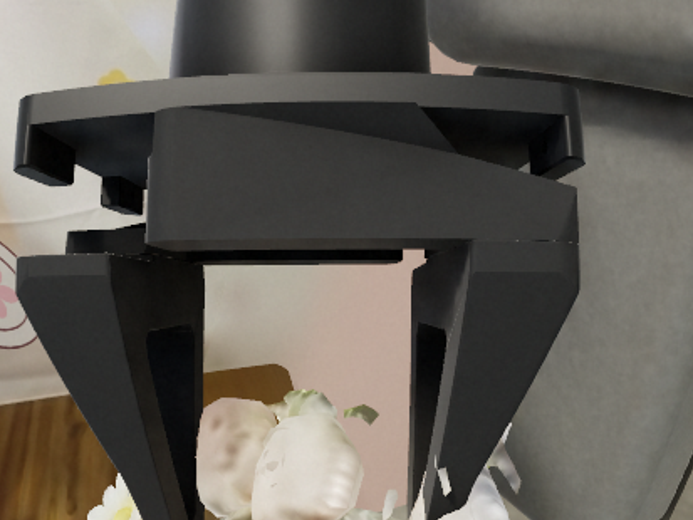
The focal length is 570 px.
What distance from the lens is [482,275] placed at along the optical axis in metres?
0.085

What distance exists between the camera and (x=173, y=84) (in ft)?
0.286

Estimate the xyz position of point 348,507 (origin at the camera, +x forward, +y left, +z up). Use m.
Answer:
(0.104, 0.000, -0.048)

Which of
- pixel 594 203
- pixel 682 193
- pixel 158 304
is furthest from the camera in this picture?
pixel 594 203

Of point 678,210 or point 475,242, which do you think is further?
point 678,210

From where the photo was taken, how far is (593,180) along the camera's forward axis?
0.827 ft

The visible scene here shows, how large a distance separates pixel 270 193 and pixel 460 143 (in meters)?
0.043

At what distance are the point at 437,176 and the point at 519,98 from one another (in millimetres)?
19

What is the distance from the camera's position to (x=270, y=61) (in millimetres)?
92

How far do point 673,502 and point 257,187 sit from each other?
536 millimetres

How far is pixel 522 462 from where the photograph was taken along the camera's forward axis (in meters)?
0.327

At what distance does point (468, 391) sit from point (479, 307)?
0.015m

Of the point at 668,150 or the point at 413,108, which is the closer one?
the point at 413,108

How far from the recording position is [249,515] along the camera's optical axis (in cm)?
11.7

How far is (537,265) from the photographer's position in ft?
0.279

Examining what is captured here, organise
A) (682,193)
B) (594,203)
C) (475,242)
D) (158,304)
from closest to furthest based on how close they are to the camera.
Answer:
(475,242)
(158,304)
(682,193)
(594,203)

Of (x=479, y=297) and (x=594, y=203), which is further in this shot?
(x=594, y=203)

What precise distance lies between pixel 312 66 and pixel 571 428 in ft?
0.875

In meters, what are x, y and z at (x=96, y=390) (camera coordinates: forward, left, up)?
(0.090, 0.043, -0.022)

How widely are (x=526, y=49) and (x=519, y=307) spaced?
0.196 metres

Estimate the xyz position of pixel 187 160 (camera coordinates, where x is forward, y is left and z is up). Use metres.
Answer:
(0.085, 0.025, 0.016)

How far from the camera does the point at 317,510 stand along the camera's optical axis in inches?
3.93

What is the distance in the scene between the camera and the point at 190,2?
0.102 m
